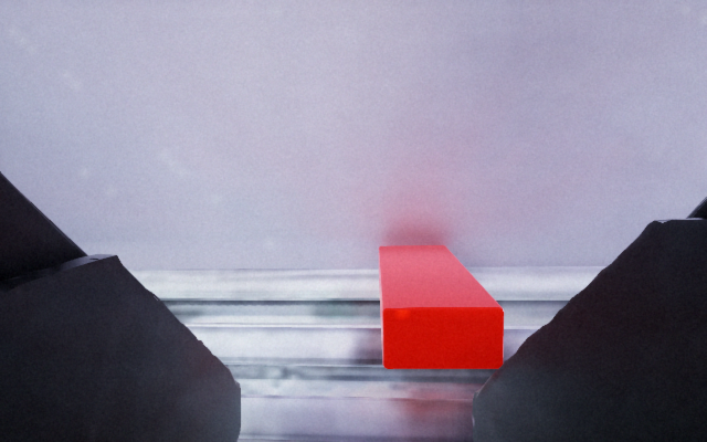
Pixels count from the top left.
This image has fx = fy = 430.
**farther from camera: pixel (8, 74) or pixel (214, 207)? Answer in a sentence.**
Pixel (214, 207) lies farther out.

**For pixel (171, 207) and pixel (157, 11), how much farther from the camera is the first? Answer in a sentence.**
Pixel (171, 207) is farther by 2 inches.

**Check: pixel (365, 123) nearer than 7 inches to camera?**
yes

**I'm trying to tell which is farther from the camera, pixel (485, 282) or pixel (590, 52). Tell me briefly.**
Looks like pixel (485, 282).

